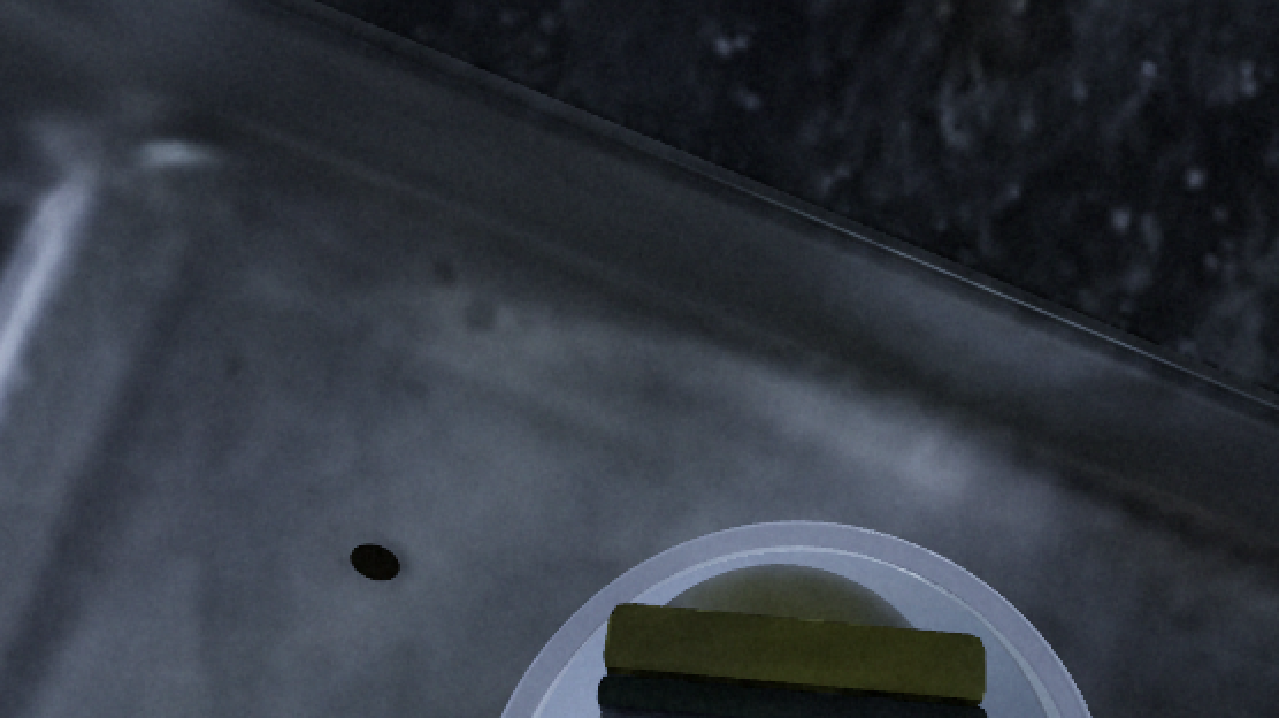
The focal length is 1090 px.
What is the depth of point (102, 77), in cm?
22.0
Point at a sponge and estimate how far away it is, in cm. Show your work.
Position in the image: (691, 696)
Opposite edges: (598, 684), (986, 717)
Size in the image = √((986 − 598)² + (717 − 684)²) = 389 px
Real size ≈ 6.8 cm
Distance = focal length × real size ÷ size in the image = 1090 × 6.8 ÷ 389 = 19.1 cm
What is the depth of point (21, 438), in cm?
25.6
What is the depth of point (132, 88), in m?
0.227
